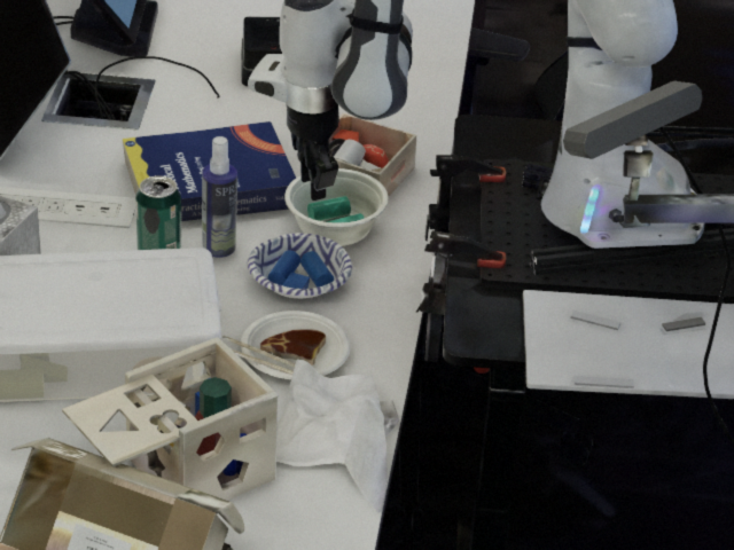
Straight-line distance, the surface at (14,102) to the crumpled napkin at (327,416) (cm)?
I get 84 cm.
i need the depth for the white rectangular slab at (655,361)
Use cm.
The white rectangular slab at (655,361) sits about 262 cm away.
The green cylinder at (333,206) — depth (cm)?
It's 309 cm away.
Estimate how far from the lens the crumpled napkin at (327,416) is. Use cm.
It's 269 cm away.
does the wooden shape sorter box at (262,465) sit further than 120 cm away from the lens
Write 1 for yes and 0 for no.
1
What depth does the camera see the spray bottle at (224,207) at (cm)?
The camera is 296 cm from the spray bottle at (224,207).
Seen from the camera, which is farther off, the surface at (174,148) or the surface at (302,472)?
That's the surface at (174,148).
